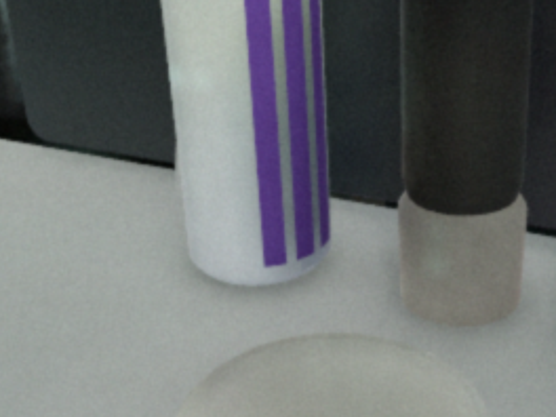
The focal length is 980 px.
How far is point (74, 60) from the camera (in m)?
0.563
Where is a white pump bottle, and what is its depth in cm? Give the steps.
Pixel: (266, 45)
Opposite edges: (166, 39), (321, 26)
Apparent size = sqrt((321 - 166)^2 + (39 - 26)^2) = 156 px
Physical size ≈ 6.8 cm
Distance = focal length * physical size / apparent size = 980 * 6.8 / 156 = 42.7 cm
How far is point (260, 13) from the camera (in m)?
0.405
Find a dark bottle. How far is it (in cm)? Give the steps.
Pixel: (449, 180)
Opposite edges: (402, 77), (528, 78)
Apparent size = sqrt((528 - 402)^2 + (78 - 77)^2) = 126 px
Physical size ≈ 5.0 cm
Distance = focal length * physical size / apparent size = 980 * 5.0 / 126 = 38.9 cm
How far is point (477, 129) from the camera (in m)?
0.386
